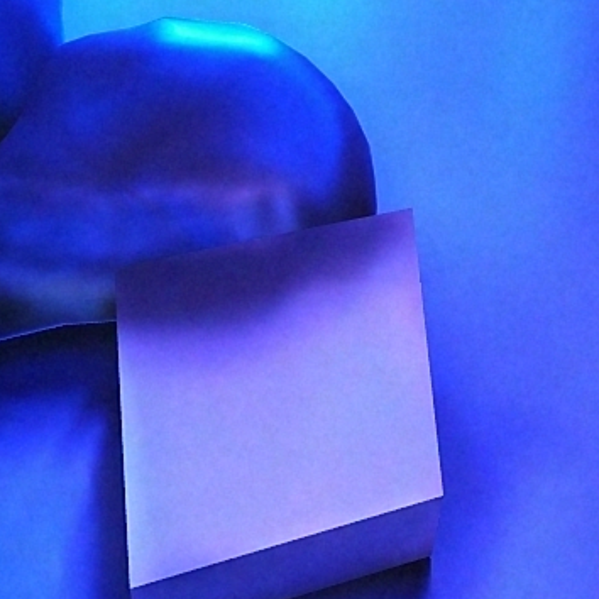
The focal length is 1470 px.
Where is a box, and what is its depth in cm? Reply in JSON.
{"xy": [254, 469], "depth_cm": 38.7}
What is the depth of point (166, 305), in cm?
42.0
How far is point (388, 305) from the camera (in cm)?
41.7
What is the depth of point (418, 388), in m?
0.400
